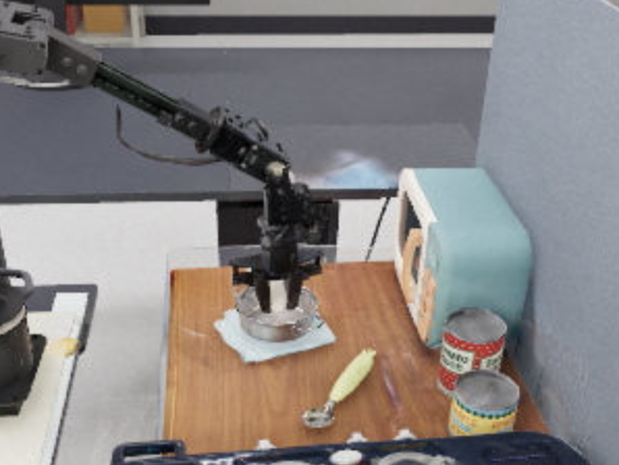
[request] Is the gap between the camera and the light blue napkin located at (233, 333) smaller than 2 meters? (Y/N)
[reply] Y.
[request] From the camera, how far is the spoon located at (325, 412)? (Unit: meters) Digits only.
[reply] 0.87
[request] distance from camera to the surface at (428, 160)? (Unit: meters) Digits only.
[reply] 1.35
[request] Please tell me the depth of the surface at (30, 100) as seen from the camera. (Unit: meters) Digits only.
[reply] 1.54
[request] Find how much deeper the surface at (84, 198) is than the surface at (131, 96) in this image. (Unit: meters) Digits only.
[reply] 0.44
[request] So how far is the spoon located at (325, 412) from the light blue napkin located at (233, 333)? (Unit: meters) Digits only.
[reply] 0.18
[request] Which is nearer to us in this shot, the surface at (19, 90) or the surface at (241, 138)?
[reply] surface at (241, 138)
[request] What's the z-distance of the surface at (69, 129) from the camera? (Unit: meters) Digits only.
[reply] 1.42
